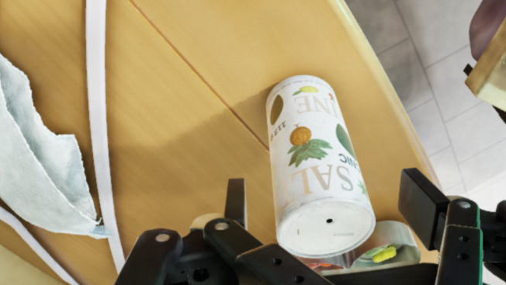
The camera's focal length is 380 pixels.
the white cylindrical container near (327,192) broader than 6.5 cm
Answer yes or no.

No

Between the pale blue cloth near (33,178) and the white cylindrical container near (327,192), which is further from where the shot was taken? Reply in plain English.

I'd go with the pale blue cloth.

